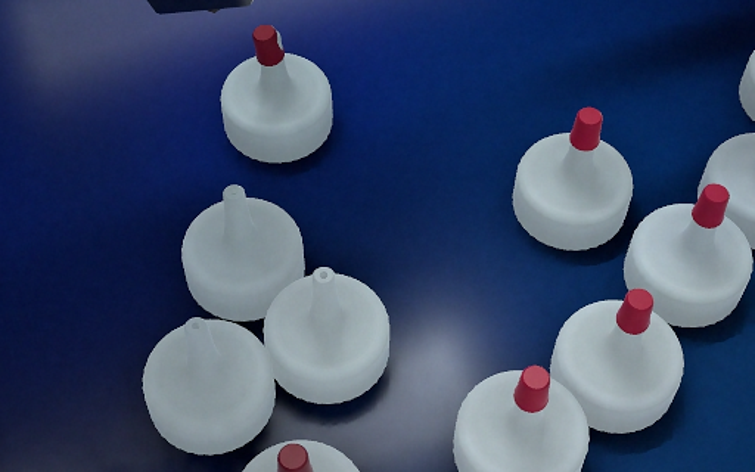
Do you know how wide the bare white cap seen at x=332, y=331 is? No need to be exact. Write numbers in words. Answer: three centimetres
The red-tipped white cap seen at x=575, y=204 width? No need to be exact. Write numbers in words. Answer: three centimetres
